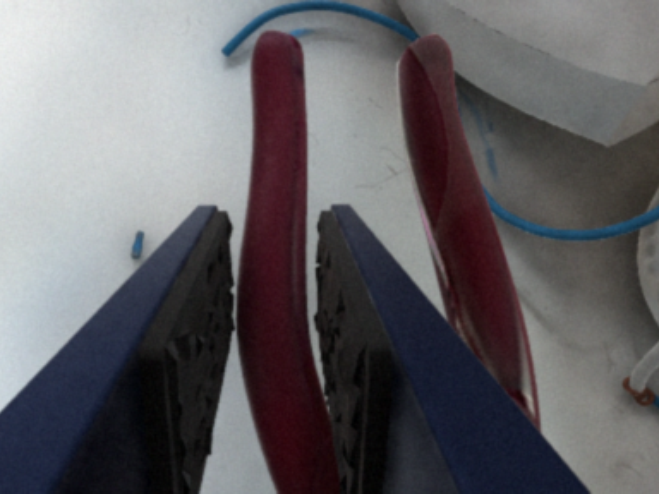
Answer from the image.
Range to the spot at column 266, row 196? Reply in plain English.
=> Somewhere near 9.2 centimeters.
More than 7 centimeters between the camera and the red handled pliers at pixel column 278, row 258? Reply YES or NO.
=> YES
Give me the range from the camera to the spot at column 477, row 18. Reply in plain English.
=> Estimated at 21.0 centimeters.
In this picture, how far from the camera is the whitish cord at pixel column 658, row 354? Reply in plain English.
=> The depth is 18.3 centimeters.
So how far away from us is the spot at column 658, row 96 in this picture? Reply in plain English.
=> Roughly 19.5 centimeters from the viewpoint.
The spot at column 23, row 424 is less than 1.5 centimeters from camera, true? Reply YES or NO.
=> NO
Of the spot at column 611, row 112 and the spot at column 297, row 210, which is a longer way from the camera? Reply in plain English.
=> the spot at column 611, row 112
